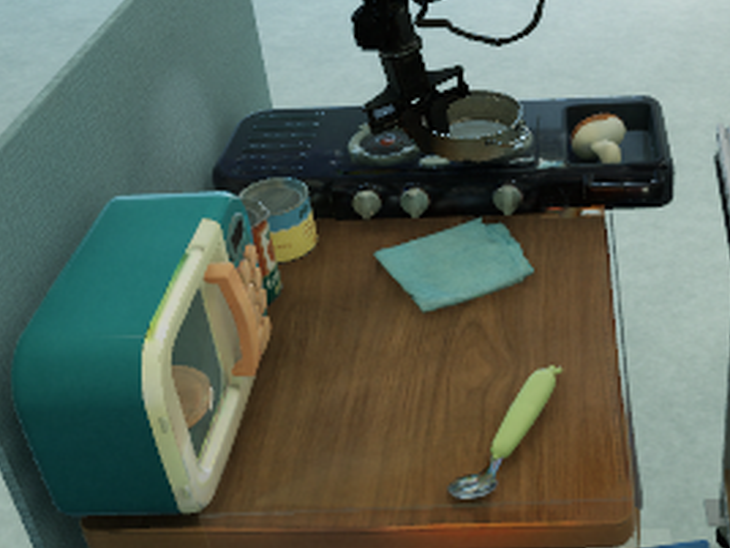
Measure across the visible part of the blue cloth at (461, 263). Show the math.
Real size ≈ 12.4 cm
Edge pixels: (399, 283), (520, 244)
Apparent size = √((520 − 399)² + (283 − 244)²) = 127 px
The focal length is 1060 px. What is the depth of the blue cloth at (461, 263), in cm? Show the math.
Depth = focal length × real size ÷ apparent size = 1060 × 12.4 ÷ 127 = 103.5 cm
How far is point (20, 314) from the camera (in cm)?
71.8
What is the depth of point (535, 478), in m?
0.760
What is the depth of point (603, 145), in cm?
107.3
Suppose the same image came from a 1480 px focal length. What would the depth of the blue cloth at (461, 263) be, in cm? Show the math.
Depth = focal length × real size ÷ apparent size = 1480 × 12.4 ÷ 127 = 144.5 cm
